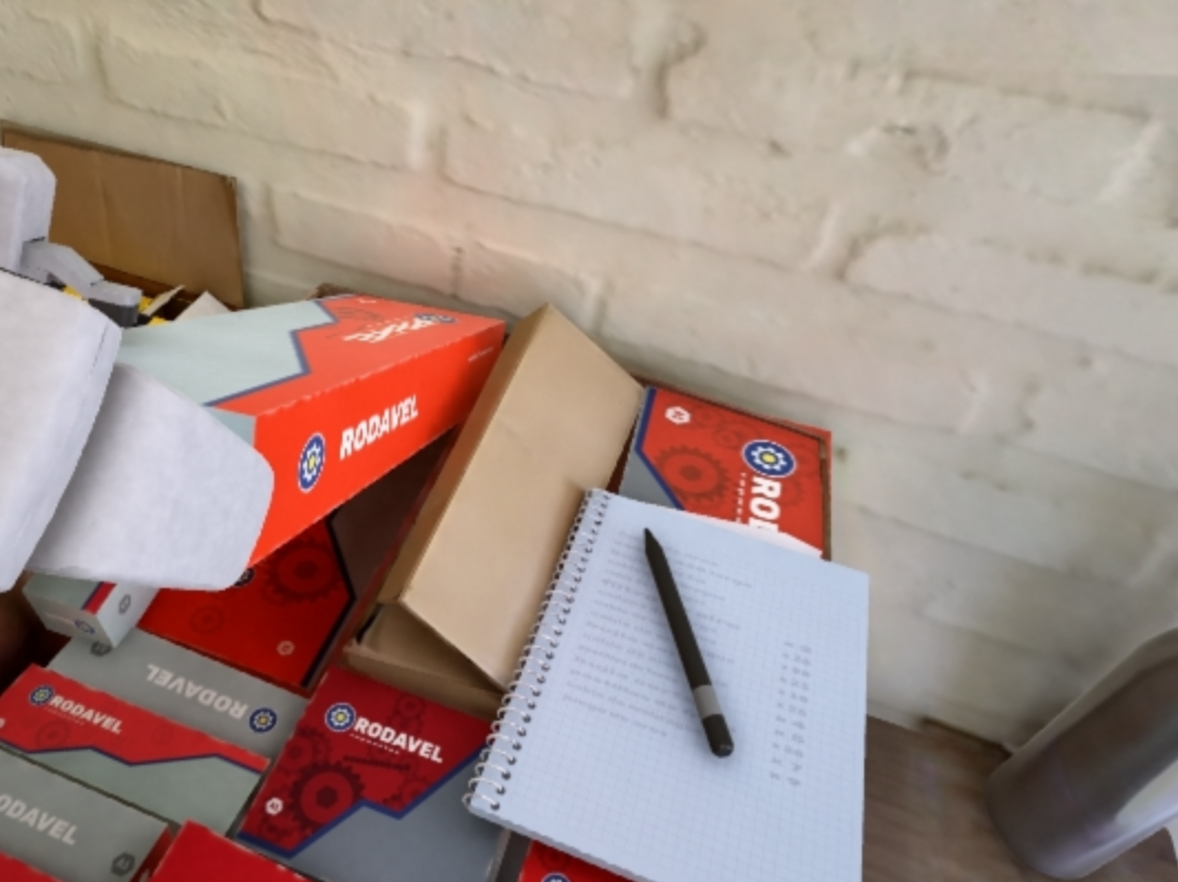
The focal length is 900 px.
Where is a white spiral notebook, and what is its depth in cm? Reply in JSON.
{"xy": [586, 757], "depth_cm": 41.2}
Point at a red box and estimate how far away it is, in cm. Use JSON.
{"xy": [726, 478], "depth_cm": 57.1}
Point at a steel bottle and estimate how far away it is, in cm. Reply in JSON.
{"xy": [1172, 690], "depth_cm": 56.4}
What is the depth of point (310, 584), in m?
0.530
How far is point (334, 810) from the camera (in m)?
0.415
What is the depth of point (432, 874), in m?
0.396
